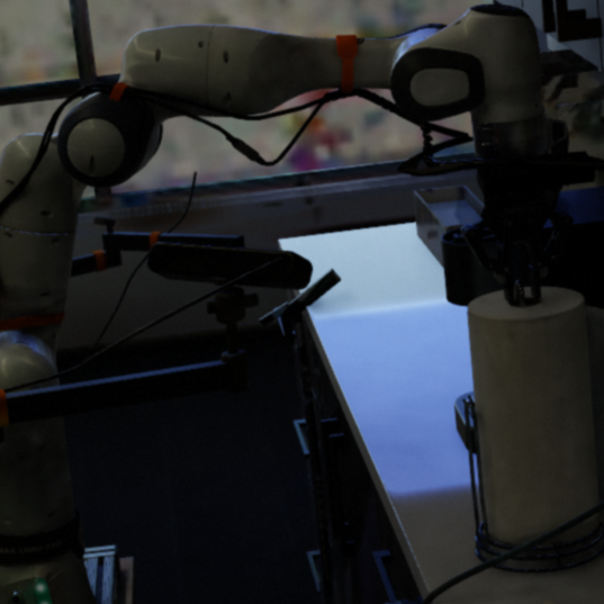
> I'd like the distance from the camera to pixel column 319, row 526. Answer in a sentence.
From the lens, pixel column 319, row 526 is about 3.65 metres away.
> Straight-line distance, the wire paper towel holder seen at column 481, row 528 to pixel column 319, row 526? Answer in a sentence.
Going straight from the wire paper towel holder seen at column 481, row 528 to pixel column 319, row 526 covers 0.96 metres.
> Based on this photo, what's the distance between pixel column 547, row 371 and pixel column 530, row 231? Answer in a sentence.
The estimated distance from pixel column 530, row 231 to pixel column 547, row 371 is 0.17 metres.
